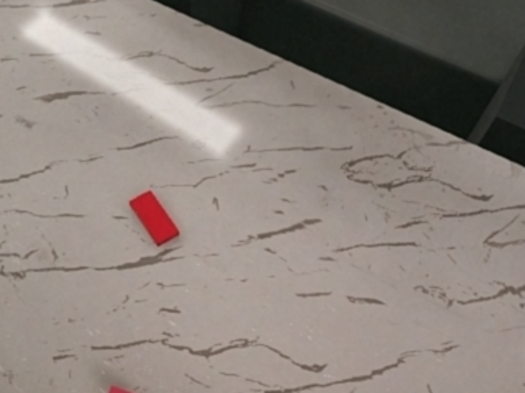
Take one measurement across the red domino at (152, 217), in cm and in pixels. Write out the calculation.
Physical size: about 2.0 cm
Endpoints: (142, 225), (164, 210)
Apparent size = sqrt((164 - 142)^2 + (225 - 210)^2) = 27 px
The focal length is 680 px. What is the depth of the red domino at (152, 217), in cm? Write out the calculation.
Distance = focal length * physical size / apparent size = 680 * 2.0 / 27 = 50.4 cm
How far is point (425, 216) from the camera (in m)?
0.53
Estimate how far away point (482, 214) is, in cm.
52.9
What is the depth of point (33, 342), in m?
0.47
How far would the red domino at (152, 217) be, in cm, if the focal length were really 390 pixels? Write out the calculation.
Distance = focal length * physical size / apparent size = 390 * 2.0 / 27 = 28.9 cm
